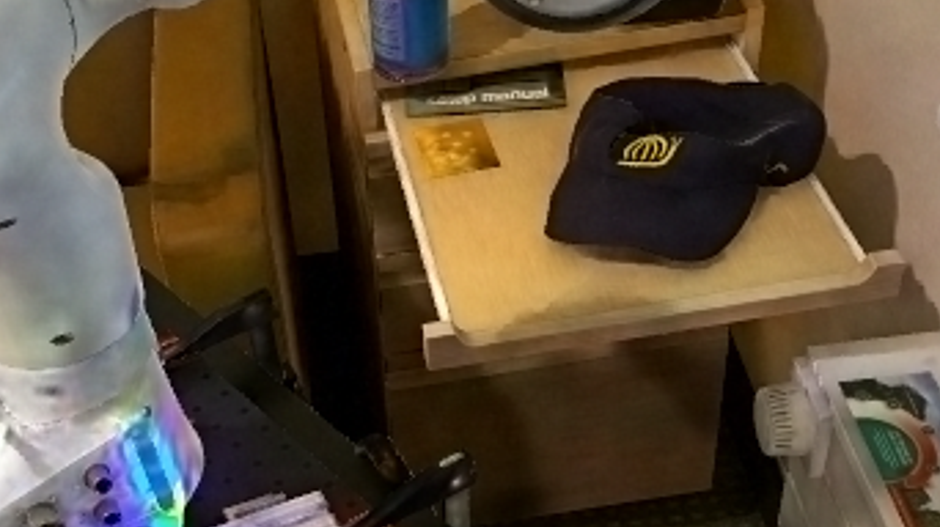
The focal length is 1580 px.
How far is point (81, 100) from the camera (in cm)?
190.1
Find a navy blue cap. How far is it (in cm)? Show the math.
Location: (702, 138)
Edges: (569, 146), (794, 181)
Size in pixels = √((794 − 569)² + (181 − 146)²) = 228 px
Real size ≈ 19.5 cm
Depth = focal length × real size ÷ size in pixels = 1580 × 19.5 ÷ 228 = 135.1 cm
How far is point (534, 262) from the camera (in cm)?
134.1
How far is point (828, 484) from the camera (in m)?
1.35
